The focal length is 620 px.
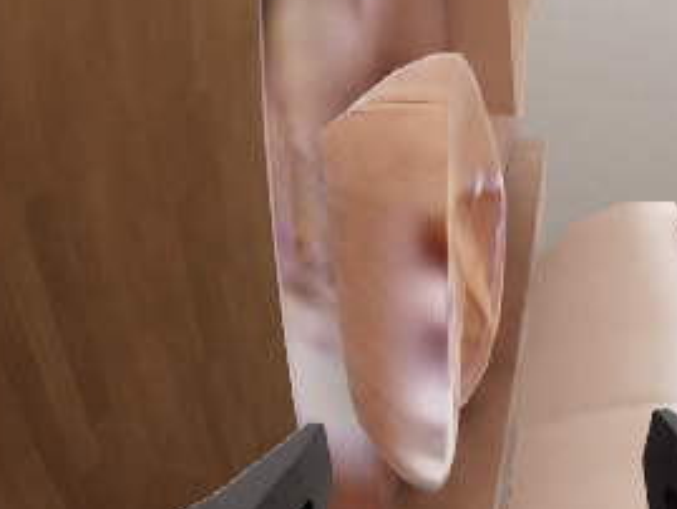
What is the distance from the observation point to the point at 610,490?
240mm

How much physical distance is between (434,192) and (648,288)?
0.996ft

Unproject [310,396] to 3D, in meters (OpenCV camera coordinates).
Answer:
(-0.010, 0.046, 0.195)

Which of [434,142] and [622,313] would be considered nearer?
[434,142]

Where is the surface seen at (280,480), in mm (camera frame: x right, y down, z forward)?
(-9, 33, 87)

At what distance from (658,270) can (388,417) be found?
0.294 meters

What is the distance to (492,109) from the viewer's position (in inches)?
11.79

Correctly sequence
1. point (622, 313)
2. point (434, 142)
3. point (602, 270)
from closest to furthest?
1. point (434, 142)
2. point (622, 313)
3. point (602, 270)

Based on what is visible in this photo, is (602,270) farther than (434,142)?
Yes

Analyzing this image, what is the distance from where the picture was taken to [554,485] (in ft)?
0.861

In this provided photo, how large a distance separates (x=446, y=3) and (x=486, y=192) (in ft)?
0.348

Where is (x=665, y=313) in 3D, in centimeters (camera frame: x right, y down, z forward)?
(19.8, 3.9, 33.7)

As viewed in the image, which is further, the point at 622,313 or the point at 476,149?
the point at 622,313

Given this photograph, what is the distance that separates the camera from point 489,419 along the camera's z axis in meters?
0.254

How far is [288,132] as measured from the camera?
0.164 metres

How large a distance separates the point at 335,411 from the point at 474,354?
0.190ft

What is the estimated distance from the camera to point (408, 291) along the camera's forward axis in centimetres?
13.0

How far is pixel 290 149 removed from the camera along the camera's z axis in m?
0.165

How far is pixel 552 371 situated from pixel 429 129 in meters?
0.281

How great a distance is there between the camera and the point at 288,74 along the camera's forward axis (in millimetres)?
158

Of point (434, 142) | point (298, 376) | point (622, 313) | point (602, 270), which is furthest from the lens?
point (602, 270)

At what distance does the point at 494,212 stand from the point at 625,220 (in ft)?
0.762

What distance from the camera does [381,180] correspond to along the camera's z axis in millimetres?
122
